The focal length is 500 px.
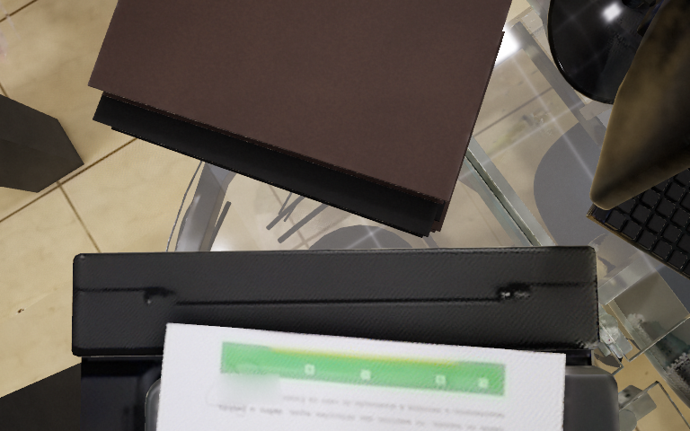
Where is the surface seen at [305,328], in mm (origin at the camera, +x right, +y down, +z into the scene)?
(-22, 63, 281)

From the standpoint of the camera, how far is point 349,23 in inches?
15.97

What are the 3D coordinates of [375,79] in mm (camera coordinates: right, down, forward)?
(25, -109, 403)

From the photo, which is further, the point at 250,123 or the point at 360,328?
the point at 250,123

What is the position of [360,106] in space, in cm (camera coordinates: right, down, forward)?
(1.3, -8.7, 40.2)

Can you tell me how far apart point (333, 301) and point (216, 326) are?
0.220ft

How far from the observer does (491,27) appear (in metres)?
0.405

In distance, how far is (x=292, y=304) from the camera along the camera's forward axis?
282 mm

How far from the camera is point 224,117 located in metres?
0.402

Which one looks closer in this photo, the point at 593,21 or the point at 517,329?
the point at 517,329

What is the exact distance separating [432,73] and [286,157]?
138mm

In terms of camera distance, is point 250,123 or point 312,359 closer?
point 312,359

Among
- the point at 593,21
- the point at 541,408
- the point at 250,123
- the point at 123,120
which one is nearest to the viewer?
the point at 541,408

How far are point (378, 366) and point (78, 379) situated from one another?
69.9cm

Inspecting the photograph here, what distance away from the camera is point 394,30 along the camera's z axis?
0.405 m

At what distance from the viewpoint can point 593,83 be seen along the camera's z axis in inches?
20.91

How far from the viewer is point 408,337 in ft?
0.919

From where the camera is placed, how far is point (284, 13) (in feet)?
1.334

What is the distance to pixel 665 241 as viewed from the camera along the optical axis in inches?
20.42

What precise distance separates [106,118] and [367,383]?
32.1cm

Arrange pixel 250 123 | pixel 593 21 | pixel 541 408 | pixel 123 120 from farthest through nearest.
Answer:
pixel 593 21 > pixel 123 120 > pixel 250 123 > pixel 541 408

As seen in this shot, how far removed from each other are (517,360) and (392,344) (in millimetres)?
66

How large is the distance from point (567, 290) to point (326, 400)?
0.146 m
